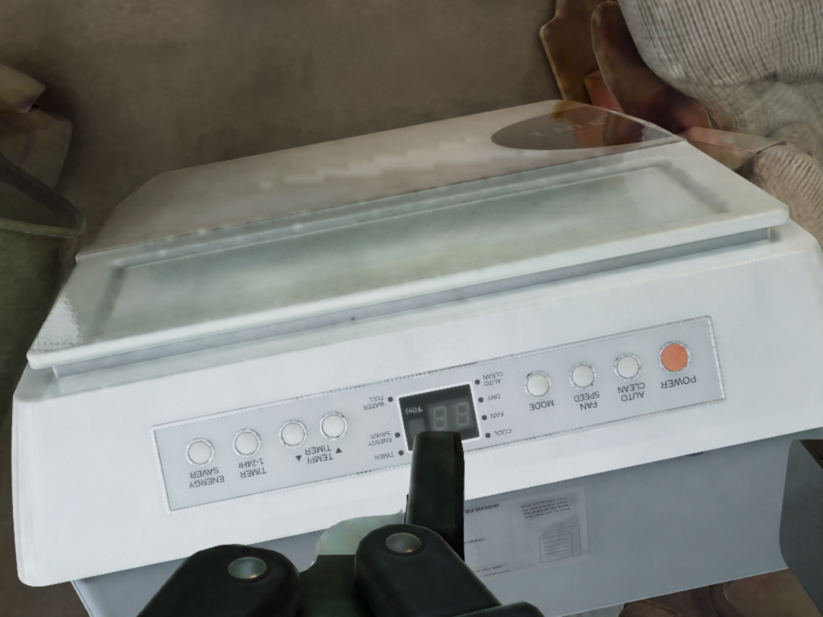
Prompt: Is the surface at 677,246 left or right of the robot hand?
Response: Right

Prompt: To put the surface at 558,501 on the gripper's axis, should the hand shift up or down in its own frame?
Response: Down

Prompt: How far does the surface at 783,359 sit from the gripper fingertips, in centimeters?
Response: 41.2 centimeters

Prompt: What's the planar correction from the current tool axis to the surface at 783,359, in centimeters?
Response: Right: 16.3 centimeters, then down: 9.7 centimeters

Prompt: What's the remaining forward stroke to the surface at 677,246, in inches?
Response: 15.6 inches

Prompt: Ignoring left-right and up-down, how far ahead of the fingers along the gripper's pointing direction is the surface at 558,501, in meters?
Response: 0.364 meters

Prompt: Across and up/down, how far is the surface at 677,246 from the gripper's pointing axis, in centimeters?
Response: Right: 10.7 centimeters, then down: 3.9 centimeters

